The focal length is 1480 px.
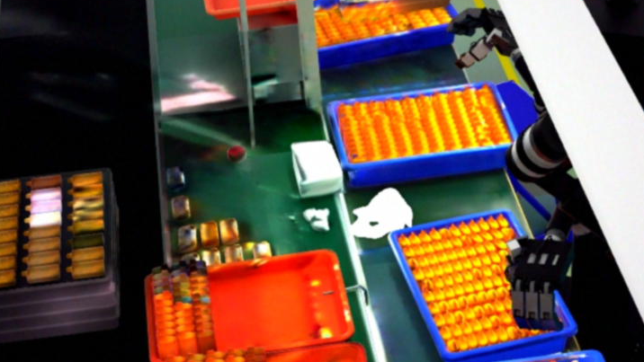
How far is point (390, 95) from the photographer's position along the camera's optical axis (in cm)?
404.6

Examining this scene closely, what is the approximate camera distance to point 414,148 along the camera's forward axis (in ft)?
12.658

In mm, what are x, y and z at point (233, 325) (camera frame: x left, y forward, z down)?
(199, 3346, 326)

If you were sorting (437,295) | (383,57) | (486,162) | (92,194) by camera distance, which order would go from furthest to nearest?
(383,57) > (486,162) > (92,194) > (437,295)

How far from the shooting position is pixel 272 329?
3.328m

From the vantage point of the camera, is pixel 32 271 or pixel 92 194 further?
pixel 92 194

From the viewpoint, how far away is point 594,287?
365.2 cm

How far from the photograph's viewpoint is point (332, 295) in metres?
3.407

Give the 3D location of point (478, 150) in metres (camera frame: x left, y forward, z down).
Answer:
(-0.403, 3.817, -0.079)

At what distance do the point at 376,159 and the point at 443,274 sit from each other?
49.3cm

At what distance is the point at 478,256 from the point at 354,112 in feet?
2.272

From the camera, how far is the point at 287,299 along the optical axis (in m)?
3.407

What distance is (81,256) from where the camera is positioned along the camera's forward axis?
3.423 metres

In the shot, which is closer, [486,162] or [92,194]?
[92,194]

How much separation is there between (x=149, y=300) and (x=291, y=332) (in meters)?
0.336

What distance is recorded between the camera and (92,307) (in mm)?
3419

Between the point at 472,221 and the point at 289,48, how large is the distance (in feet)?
2.629
